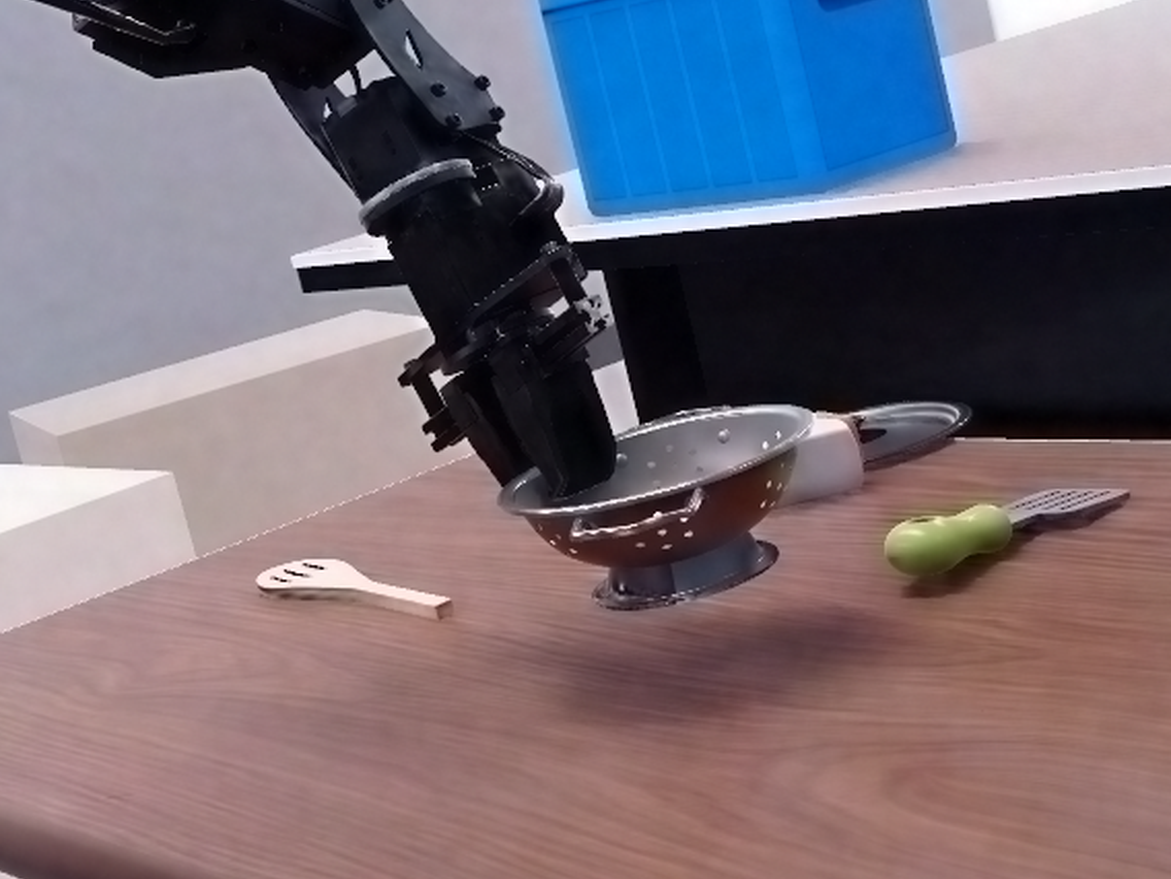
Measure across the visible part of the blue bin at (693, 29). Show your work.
True size ~ 17.9 cm
Edges: (564, 115), (933, 26)
Size in pixels = sqrt((933 - 564)**2 + (115 - 26)**2) = 380 px
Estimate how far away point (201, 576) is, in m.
1.01
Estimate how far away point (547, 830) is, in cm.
60.7
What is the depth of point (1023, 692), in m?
0.62
